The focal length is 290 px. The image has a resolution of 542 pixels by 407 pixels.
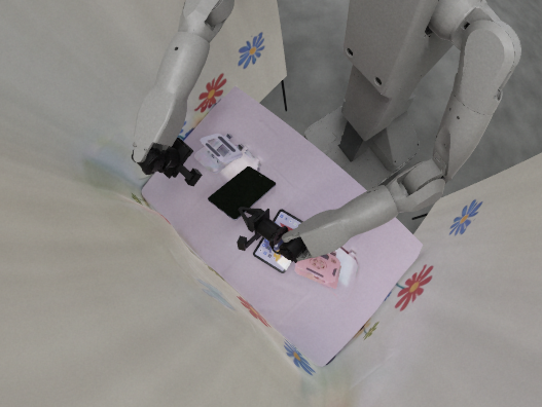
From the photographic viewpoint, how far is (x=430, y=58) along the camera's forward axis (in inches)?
25.92

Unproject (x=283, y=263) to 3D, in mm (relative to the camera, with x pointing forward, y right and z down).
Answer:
(1026, 46, 218)

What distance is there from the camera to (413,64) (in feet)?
2.072

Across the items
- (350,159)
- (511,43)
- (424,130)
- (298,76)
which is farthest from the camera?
(298,76)

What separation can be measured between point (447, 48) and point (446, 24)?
12.95 inches

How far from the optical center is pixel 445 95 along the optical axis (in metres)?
1.820

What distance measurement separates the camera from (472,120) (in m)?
0.512

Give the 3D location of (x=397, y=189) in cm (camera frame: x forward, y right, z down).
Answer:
(73.2, 34.6, -3.8)

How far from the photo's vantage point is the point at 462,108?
514 millimetres

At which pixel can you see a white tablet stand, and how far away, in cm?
(215, 161), 111.5 cm

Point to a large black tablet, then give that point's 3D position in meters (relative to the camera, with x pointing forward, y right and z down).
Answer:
(244, 186), at (0.982, -0.092, -0.059)

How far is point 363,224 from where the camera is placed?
74.7cm

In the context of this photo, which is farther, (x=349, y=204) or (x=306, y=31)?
(x=306, y=31)

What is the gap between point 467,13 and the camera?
14.89 inches

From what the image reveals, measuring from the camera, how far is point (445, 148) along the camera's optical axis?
0.635 metres

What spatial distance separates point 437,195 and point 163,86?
756 mm

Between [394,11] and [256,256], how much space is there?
2.887ft

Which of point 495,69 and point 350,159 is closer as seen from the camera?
point 495,69

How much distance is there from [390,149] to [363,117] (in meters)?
0.435
